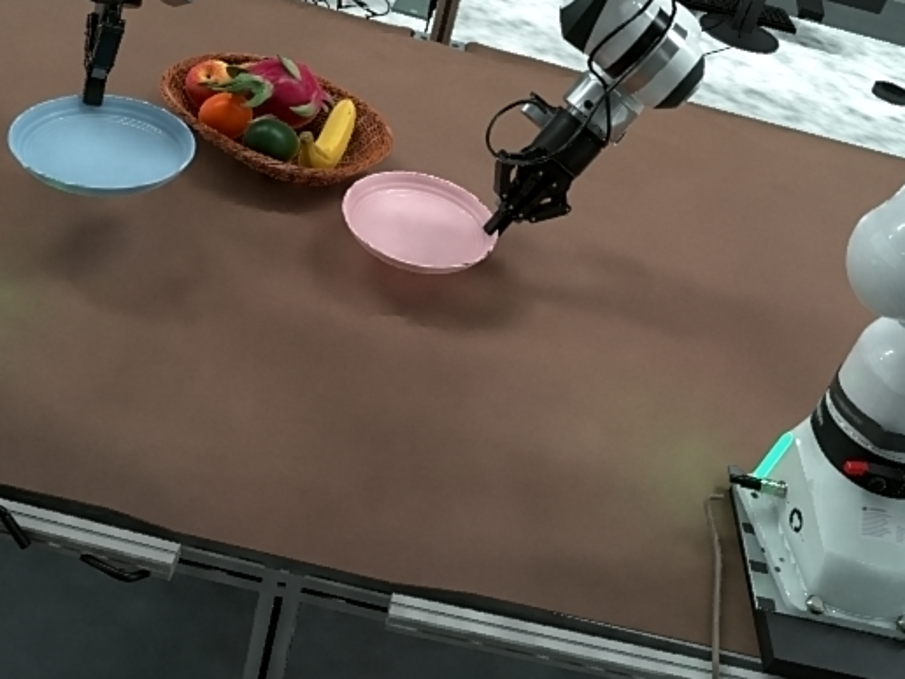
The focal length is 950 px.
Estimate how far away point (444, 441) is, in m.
0.999
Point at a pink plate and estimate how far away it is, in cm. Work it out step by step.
Position in the image: (420, 239)
Opposite edges: (343, 201), (494, 244)
Size in pixels = √((494 - 343)² + (244 - 201)²) = 157 px
Real size ≈ 19.7 cm
Distance from the camera = focal length · real size / size in pixels = 950 · 19.7 / 157 = 119.2 cm
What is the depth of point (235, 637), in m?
1.560
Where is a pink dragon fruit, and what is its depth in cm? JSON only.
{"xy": [267, 90], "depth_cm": 129.6}
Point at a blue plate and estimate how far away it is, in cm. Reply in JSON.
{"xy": [128, 135], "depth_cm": 114.5}
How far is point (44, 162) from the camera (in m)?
1.064
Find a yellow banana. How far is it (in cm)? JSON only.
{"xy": [318, 151], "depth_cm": 126.4}
